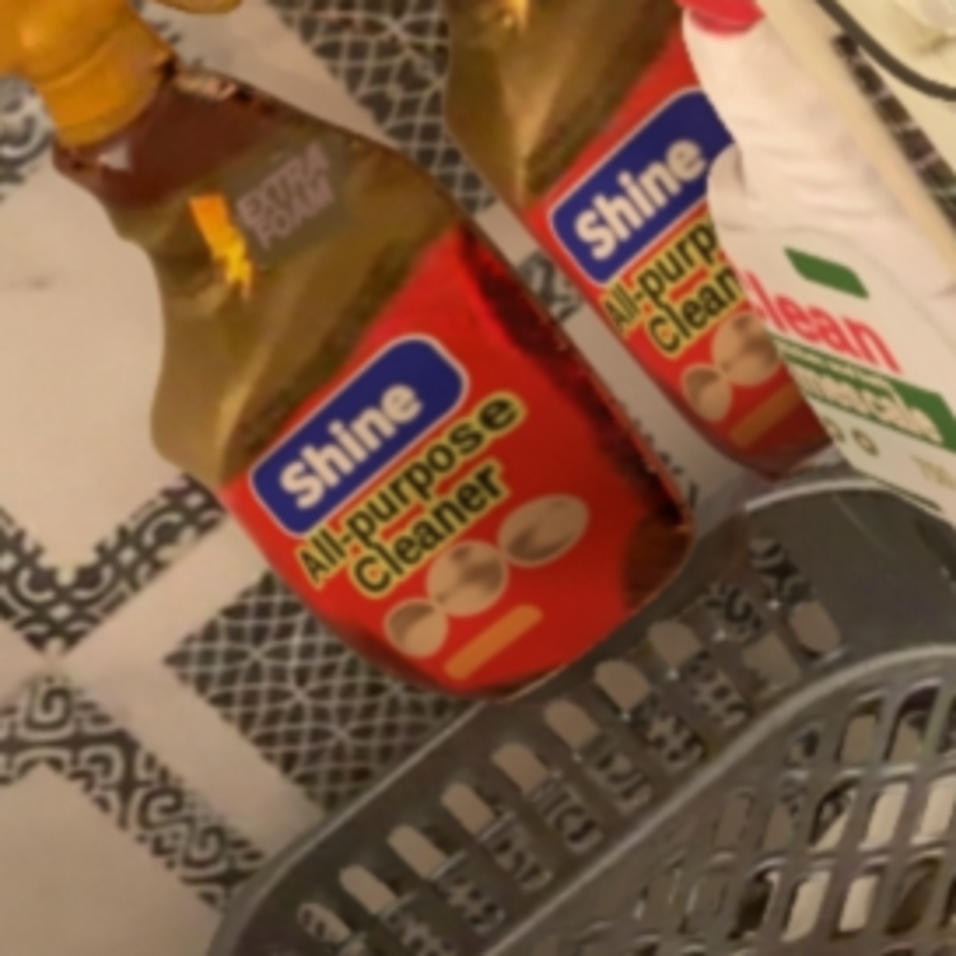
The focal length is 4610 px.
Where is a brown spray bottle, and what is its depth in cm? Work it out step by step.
Location: (330, 253)
Opposite edges: (207, 486), (496, 245)
Span in the image = √((496 - 207)² + (486 - 245)²) = 376 px
Real span ≈ 9.7 cm
Depth = focal length × real span / span in the image = 4610 × 9.7 / 376 = 118.9 cm
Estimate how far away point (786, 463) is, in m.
1.250
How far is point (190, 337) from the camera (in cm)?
115.5
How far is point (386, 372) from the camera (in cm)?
116.6
